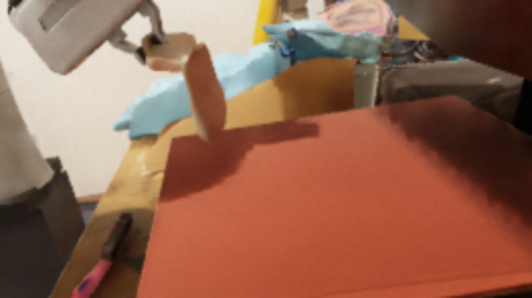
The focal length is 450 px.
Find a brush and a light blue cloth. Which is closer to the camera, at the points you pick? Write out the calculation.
Brush: pixel (118, 238), depth ≈ 48.9 cm
Light blue cloth: pixel (328, 41), depth ≈ 78.9 cm
Depths: 48.9 < 78.9
Answer: brush
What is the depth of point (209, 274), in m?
0.308
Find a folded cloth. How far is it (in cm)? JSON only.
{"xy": [213, 114], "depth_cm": 50.1}
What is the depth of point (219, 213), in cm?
38.4
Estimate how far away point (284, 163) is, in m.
0.464
